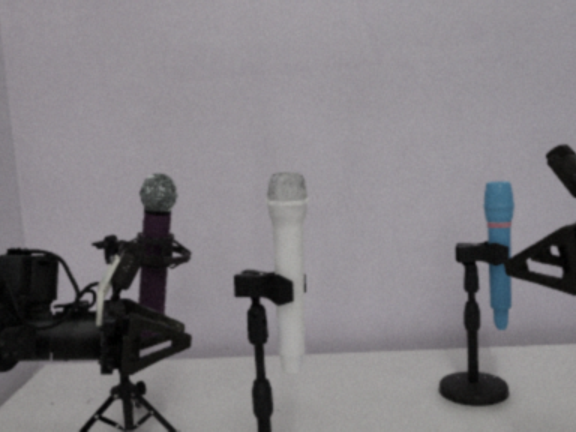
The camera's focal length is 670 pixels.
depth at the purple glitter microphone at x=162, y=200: 899mm
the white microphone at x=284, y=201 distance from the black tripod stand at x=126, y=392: 448mm
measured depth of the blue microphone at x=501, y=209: 1030mm
